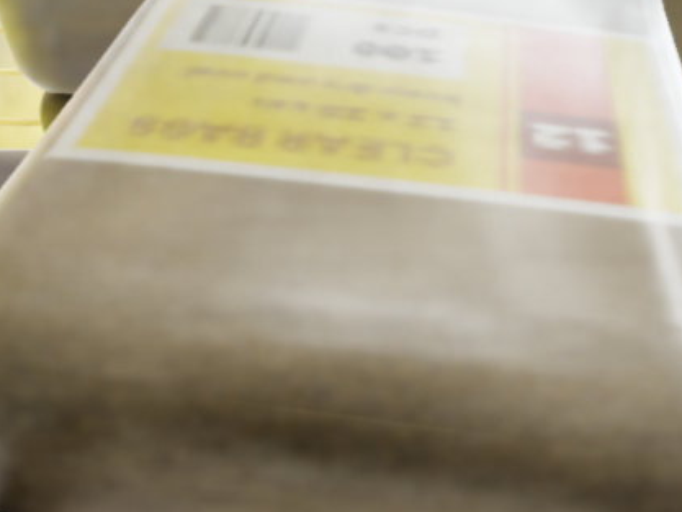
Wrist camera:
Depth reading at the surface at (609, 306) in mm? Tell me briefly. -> 92 millimetres, roughly.
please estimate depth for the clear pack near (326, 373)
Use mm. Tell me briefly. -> Roughly 86 millimetres from the viewpoint.
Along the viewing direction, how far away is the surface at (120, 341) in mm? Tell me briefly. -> About 89 millimetres.
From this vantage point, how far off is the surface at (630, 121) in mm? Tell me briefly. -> It's 125 millimetres away.
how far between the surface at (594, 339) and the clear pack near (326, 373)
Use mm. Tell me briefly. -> Roughly 31 millimetres.
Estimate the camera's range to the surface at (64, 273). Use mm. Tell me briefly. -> 95 millimetres from the camera.
